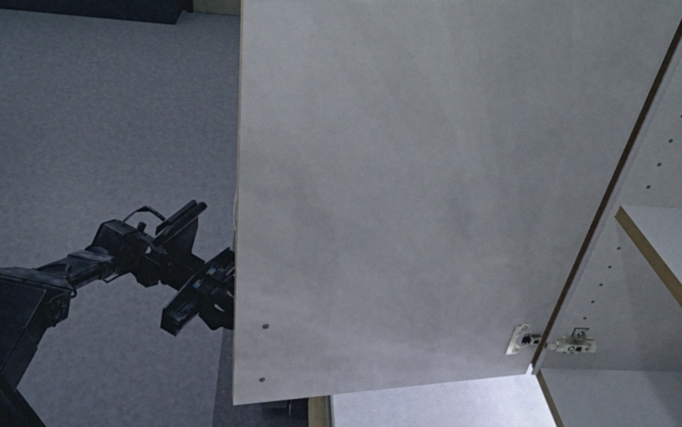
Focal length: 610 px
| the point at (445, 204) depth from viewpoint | 70.4 cm |
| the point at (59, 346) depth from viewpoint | 236.0 cm |
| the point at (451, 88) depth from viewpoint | 61.7 cm |
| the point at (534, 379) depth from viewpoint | 136.9 cm |
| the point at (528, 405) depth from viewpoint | 130.6 cm |
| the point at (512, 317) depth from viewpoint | 85.2 cm |
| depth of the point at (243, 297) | 72.0 cm |
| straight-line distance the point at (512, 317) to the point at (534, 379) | 59.8 cm |
